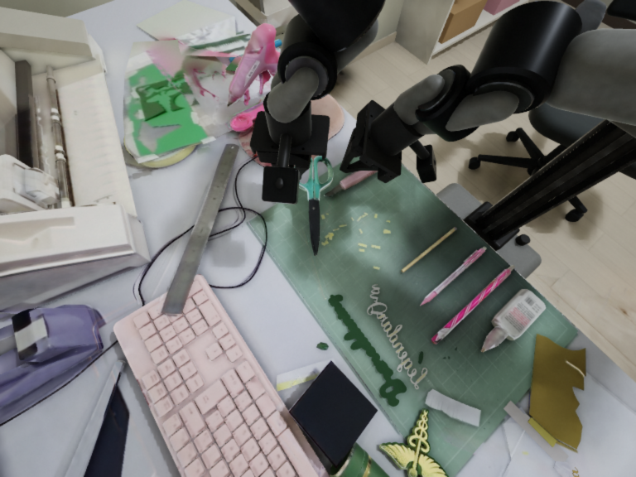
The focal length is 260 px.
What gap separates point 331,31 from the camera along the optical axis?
20.6cm

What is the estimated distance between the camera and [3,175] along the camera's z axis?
1.151ft

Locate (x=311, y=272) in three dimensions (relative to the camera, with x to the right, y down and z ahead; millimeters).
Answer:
(-10, 54, 414)

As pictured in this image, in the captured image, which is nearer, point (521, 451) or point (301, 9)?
point (301, 9)

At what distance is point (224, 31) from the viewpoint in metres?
0.63

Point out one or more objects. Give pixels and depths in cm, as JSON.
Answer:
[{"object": "gold sheet", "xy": [558, 384], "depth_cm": 35.6}, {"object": "purple tape dispenser", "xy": [68, 334], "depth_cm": 33.4}, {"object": "glue gun stand", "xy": [241, 123], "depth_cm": 51.0}, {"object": "pink keyboard", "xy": [214, 438], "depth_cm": 31.0}, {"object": "green cutting mat", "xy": [418, 216], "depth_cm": 45.3}, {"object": "steel ruler", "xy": [223, 168], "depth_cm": 48.3}]

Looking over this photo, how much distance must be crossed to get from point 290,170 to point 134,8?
0.78 m

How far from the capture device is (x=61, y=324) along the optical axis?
334 millimetres

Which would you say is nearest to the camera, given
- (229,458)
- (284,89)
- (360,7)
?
(360,7)

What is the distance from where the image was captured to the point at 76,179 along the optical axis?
43.6cm

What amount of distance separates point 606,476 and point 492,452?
138 millimetres

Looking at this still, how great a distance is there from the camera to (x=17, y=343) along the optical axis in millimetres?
297

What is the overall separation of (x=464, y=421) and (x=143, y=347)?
0.44 metres

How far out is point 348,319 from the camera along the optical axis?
38.4 cm

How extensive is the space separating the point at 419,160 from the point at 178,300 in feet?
1.34

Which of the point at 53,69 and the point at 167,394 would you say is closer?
the point at 167,394

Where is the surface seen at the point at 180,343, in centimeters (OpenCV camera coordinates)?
(-18.6, 14.2, 35.0)

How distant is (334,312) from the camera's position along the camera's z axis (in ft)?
1.28
